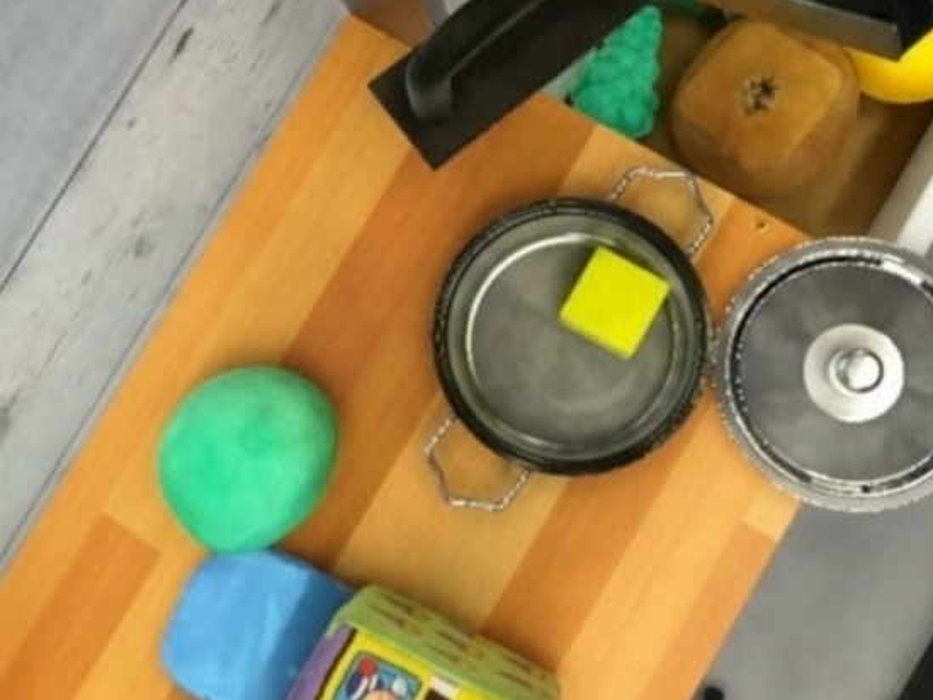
Jaw opening for the green ball at (264, 427)? Round it.
Answer:
roughly 7 cm
gripper aperture needed for the yellow block at (597, 299)? Round it.
Answer:
Maybe 3 cm.
How far into the scene is the steel pot lid at (852, 332), counting from the camera? Round it.
Answer:
Around 40 cm.
What's the distance from my viewpoint to the small steel pan at (510, 296)? Round it.
Answer:
42 cm from the camera.
How much distance separates the camera from the green ball at (264, 427)? Round it.
Answer:
I'd estimate 37 cm.
Compare the depth of the brown rounded block at (787, 85) and the yellow block at (597, 299); which is closer to the camera?
Answer:
I'd say the yellow block.
